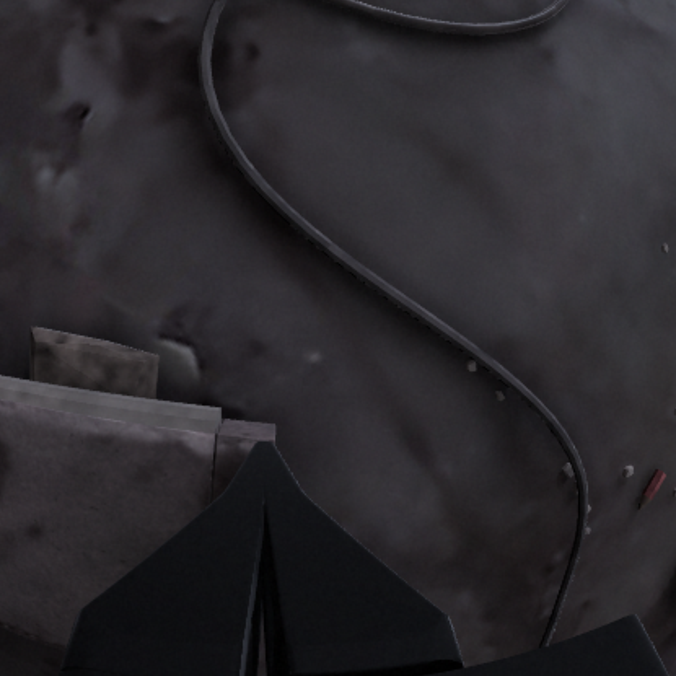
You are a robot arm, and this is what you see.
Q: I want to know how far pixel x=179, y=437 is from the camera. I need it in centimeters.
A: ~11.2 cm
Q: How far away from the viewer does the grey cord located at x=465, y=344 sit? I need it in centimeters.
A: ~15.2 cm
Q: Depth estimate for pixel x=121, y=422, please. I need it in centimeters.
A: ~11.0 cm
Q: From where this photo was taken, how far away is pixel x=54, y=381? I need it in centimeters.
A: ~12.0 cm
